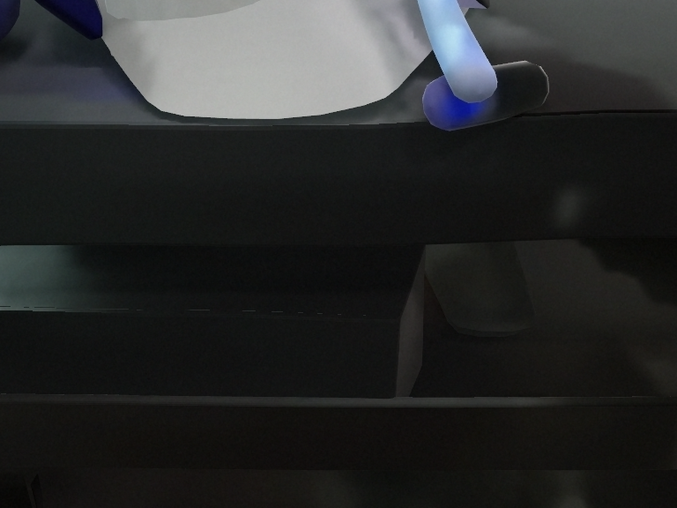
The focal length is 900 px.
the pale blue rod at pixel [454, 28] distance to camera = 39 centimeters
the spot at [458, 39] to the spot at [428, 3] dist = 3 centimeters
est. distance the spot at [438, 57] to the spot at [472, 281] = 26 centimeters
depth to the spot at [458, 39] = 38 centimeters
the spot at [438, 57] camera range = 38 centimeters
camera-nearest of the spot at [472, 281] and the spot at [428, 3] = the spot at [428, 3]
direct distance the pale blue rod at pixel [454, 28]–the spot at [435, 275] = 29 centimeters
